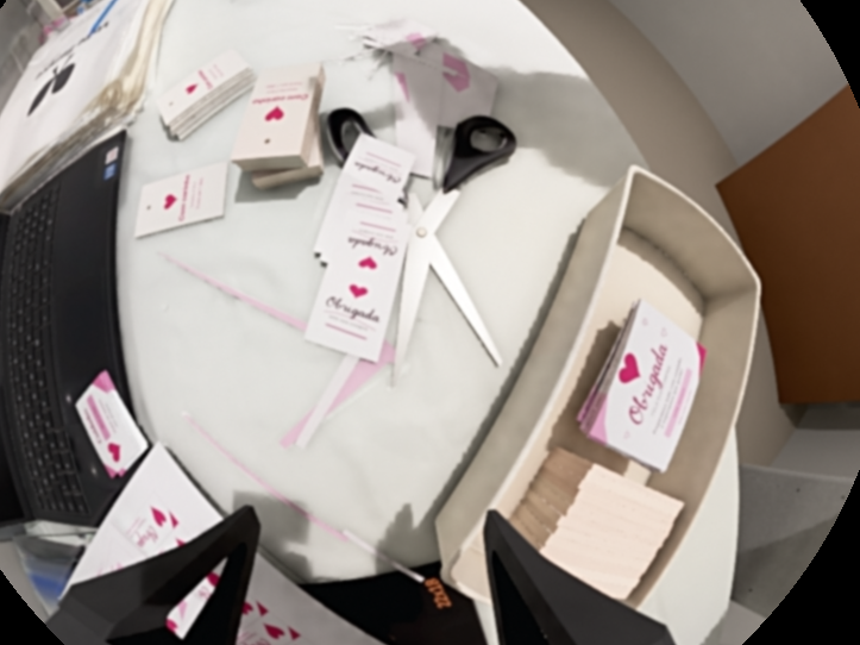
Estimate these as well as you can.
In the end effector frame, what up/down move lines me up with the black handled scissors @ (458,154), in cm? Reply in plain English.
In the gripper's frame, the black handled scissors @ (458,154) sits relative to its pointing line, up or down, at 14.5cm up.

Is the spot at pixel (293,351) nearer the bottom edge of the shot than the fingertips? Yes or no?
No.

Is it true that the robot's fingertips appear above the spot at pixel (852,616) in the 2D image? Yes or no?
Yes.

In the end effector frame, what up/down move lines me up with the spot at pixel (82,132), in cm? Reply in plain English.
In the gripper's frame, the spot at pixel (82,132) sits relative to its pointing line, up or down, at 21.4cm up.

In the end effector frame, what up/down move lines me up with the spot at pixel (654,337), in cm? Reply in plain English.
In the gripper's frame, the spot at pixel (654,337) sits relative to its pointing line, up or down, at 4.1cm up.

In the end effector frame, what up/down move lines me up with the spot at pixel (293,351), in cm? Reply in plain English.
In the gripper's frame, the spot at pixel (293,351) sits relative to its pointing line, up or down, at 2.2cm up.

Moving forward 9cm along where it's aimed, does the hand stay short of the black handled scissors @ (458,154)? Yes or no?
Yes

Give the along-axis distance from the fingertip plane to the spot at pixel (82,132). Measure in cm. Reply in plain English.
Ignoring sideways offset, the spot at pixel (82,132) is ahead of the fingertips along the gripper's axis by 16.3cm.

